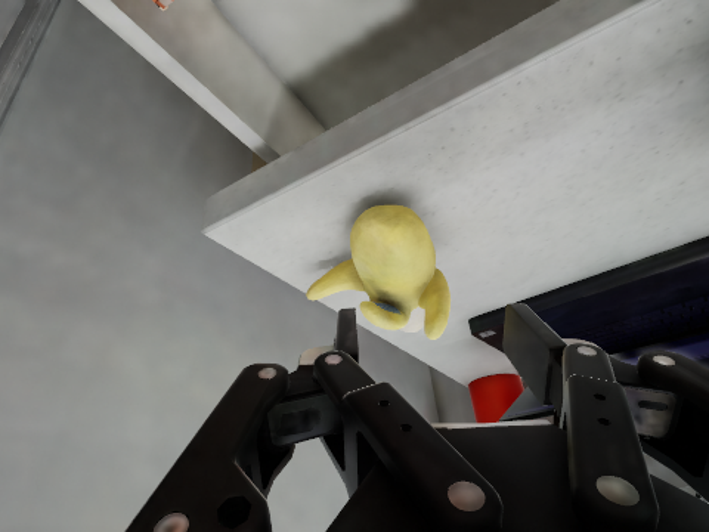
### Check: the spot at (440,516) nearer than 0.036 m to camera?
no

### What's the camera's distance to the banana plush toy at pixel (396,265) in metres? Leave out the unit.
0.243

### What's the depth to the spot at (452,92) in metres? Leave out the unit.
0.209

